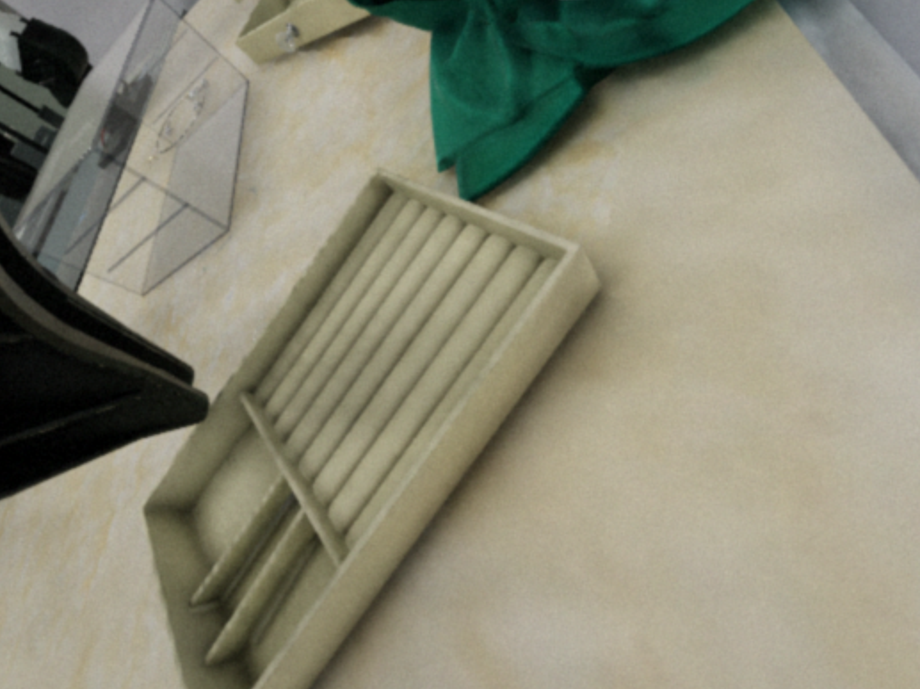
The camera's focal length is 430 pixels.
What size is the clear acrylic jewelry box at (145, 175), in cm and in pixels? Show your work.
Actual size: about 26.4 cm
Edges: (97, 277), (209, 42)
Size in pixels = sqrt((209 - 97)^2 + (277 - 42)^2) = 260 px
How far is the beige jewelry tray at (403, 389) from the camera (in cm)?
18.3
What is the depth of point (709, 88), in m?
0.175
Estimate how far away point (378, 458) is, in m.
0.177
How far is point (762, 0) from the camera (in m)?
0.177
